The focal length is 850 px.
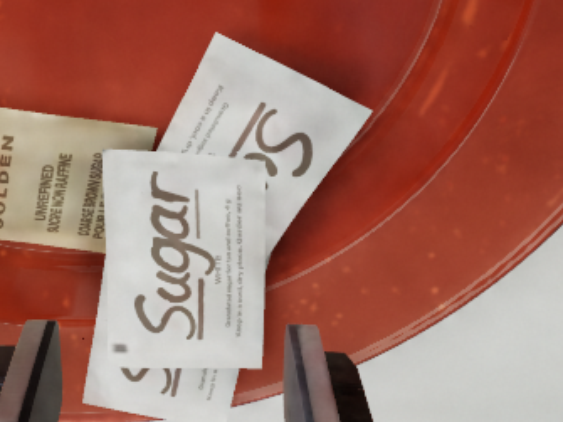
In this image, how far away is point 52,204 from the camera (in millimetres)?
209

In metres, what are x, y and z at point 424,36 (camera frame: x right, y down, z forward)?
(0.032, -0.040, 0.199)

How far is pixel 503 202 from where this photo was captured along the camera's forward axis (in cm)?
21.3

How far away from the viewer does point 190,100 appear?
195mm

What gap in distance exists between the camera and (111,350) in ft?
0.73

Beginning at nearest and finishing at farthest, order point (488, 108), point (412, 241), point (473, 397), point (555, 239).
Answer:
point (488, 108)
point (412, 241)
point (555, 239)
point (473, 397)

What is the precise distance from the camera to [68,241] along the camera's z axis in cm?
21.8

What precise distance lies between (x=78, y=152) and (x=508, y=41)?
0.331ft

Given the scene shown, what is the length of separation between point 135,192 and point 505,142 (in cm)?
8.8

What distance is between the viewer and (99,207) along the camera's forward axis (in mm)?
213

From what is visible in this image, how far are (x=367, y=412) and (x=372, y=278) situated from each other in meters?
0.07

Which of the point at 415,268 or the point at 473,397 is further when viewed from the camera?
the point at 473,397

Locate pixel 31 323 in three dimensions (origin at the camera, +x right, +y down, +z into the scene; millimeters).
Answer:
(-51, 23, 168)

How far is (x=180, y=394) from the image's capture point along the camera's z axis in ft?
0.77

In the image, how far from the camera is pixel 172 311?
218 mm

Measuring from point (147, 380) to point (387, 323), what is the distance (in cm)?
6.7
